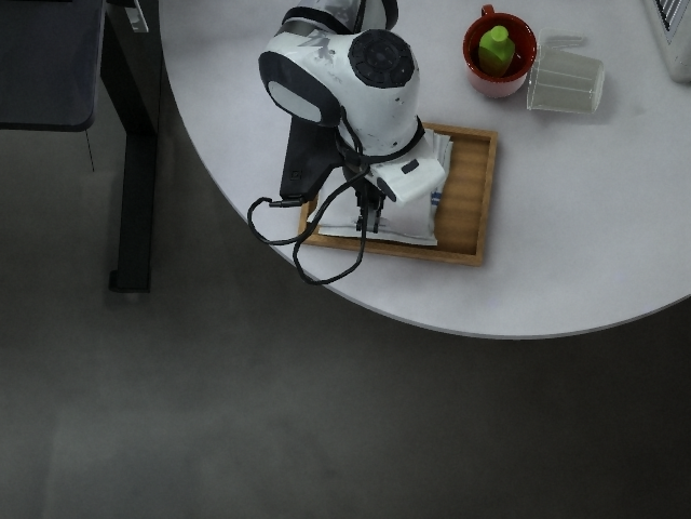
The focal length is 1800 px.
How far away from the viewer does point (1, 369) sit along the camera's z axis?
297.8 centimetres

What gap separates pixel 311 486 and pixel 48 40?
1.107m

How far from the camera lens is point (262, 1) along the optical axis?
91.53 inches

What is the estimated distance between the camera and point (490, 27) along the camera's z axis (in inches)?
88.74

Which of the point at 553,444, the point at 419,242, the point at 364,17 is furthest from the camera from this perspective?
the point at 553,444

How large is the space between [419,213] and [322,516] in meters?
0.848

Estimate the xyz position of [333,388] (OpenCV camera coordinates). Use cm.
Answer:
(-2.0, 21.2, 295.9)

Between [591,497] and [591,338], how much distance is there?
0.261 m

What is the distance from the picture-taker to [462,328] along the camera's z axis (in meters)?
2.220

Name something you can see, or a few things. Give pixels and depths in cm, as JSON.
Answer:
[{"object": "green bottle", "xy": [491, 50], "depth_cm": 220.6}, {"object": "wooden tray wall", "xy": [454, 257], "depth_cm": 221.5}, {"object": "clear cup", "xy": [585, 77], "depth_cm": 221.7}]

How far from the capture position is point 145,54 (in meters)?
2.797

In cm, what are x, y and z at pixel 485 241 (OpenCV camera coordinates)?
(17.4, -2.2, 224.5)

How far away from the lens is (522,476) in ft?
9.577

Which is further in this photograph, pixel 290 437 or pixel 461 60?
pixel 290 437

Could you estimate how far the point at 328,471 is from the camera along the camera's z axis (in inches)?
115.24

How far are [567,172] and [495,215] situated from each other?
0.107 metres

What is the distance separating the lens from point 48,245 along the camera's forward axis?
3.025 meters

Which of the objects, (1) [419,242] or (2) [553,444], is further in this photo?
(2) [553,444]
